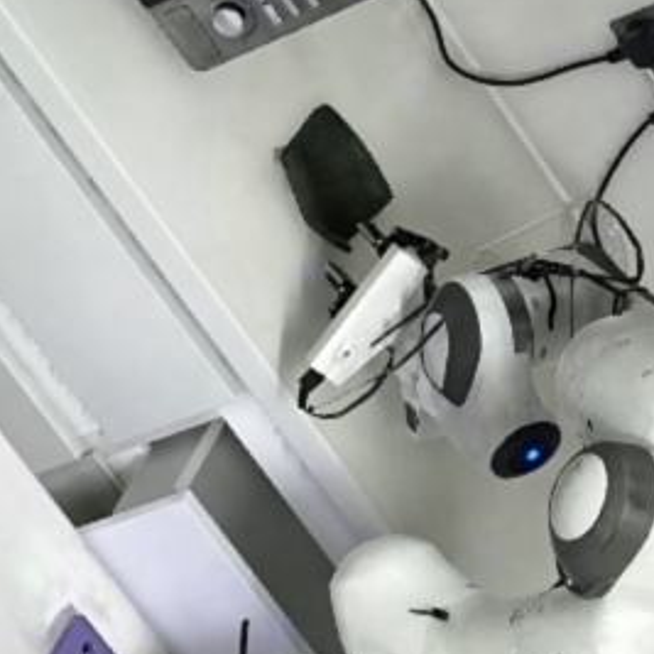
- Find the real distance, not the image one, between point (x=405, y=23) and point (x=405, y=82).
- approximately 0.07 meters
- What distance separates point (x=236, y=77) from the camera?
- approximately 3.07 meters
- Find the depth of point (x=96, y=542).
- approximately 2.98 meters
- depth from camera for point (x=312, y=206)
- approximately 3.08 meters
